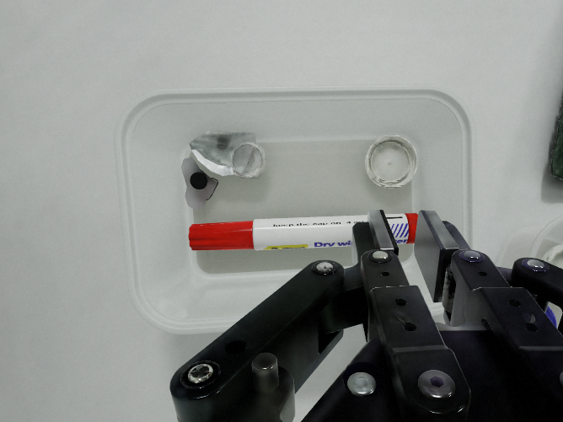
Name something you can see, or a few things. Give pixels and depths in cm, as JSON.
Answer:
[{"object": "white cap", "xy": [401, 158], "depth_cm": 23.3}, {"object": "marker", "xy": [321, 227], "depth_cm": 22.2}]

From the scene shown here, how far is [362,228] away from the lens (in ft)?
0.49

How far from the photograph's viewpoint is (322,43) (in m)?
0.24

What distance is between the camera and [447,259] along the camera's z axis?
0.12m

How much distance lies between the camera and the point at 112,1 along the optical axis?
0.24m

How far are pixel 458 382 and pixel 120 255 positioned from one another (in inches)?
8.84

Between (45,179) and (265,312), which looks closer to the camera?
(265,312)

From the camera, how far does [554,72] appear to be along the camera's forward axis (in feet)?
0.75

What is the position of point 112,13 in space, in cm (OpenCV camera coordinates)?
(-9.3, -11.2, 24.3)

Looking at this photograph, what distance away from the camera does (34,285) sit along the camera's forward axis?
0.827 ft

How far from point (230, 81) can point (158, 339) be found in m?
0.16

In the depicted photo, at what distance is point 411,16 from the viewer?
233mm

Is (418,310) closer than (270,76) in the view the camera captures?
Yes

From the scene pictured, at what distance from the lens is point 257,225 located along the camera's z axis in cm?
22.5

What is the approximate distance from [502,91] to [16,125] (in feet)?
0.95

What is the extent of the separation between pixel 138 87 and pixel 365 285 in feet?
0.64

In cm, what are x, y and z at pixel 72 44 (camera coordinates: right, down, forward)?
(-11.5, -9.4, 24.5)
